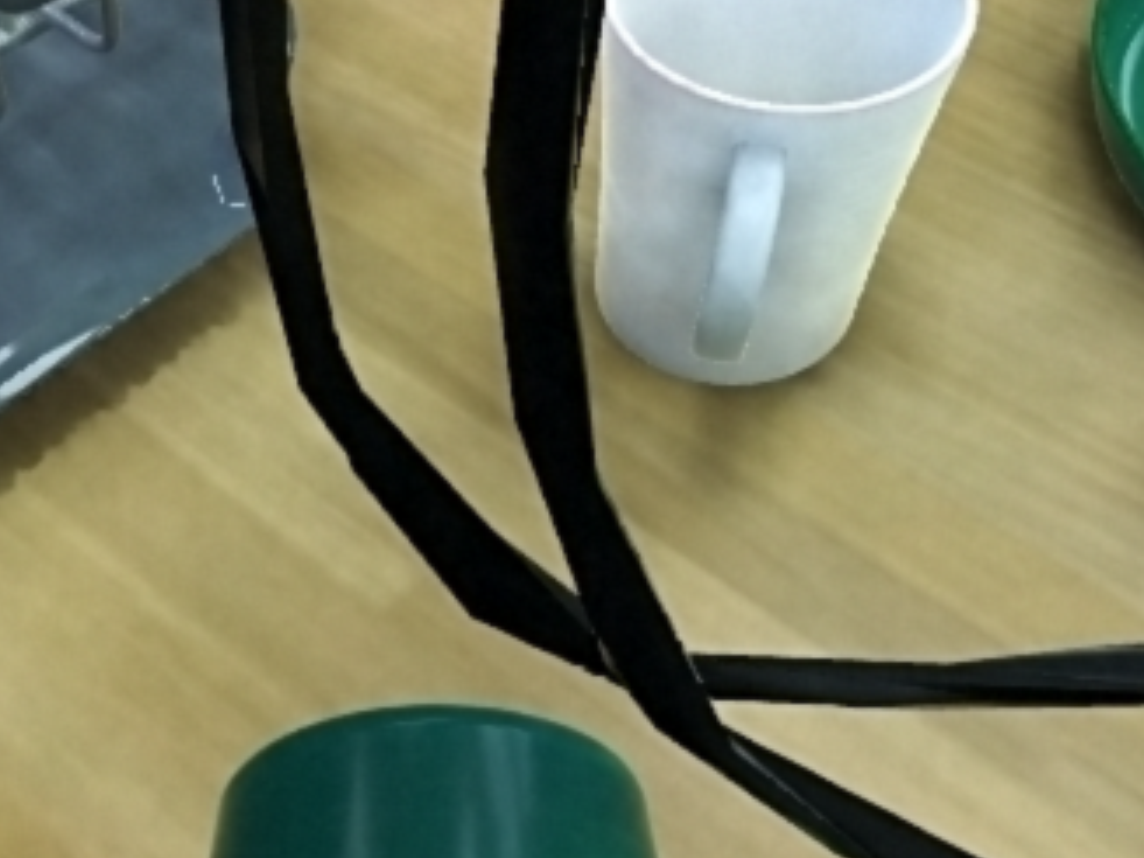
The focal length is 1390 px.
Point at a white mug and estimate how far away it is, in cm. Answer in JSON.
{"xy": [753, 106], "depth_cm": 25.7}
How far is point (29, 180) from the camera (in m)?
0.34
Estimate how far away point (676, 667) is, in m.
0.07
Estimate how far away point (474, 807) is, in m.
0.16
